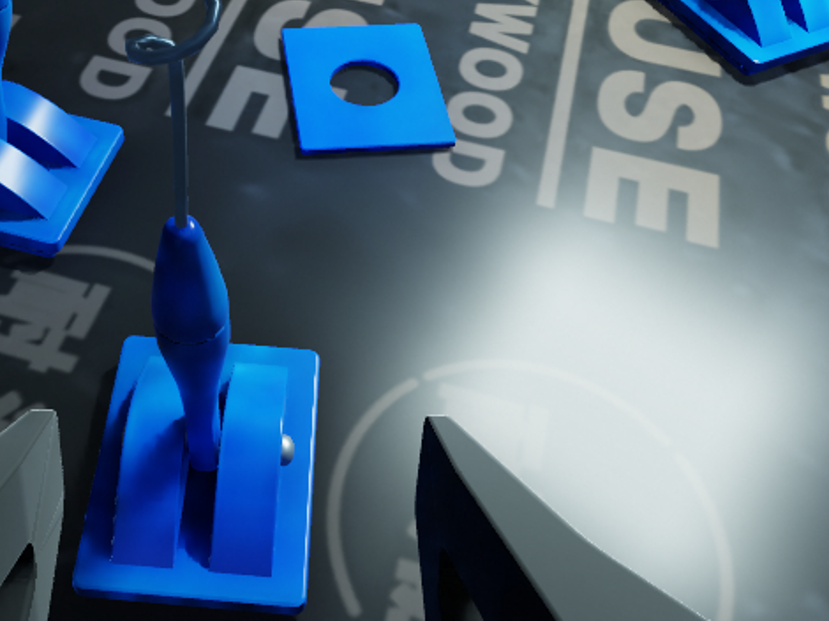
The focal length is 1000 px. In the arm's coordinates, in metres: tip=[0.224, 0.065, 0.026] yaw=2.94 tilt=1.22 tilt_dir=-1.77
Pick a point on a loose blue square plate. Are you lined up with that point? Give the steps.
Loose blue square plate: pixel (339, 44)
Going straight down, the gripper lands at: (239, 590)
Offset right in the picture ≈ 0.020 m
Offset up in the picture ≈ 0.131 m
Picture right, in the arm's axes = (cos(yaw), sin(yaw)) = (cos(2.94), sin(2.94)) = (-0.980, 0.200)
Picture up, in the arm's axes = (-sin(yaw), cos(yaw)) = (-0.200, -0.980)
Move = offset right × picture right + offset up × picture up = 0.020 × (-0.980, 0.200) + 0.131 × (-0.200, -0.980) = (-0.046, -0.124) m
Goal = tip + move = (0.224, 0.065) + (-0.046, -0.124) = (0.178, -0.059) m
Distance to move = √((-0.046)² + (-0.124)²) = 0.132 m
Lined up (within 0.02 m)? 0.132 ≥ 0.02, so no
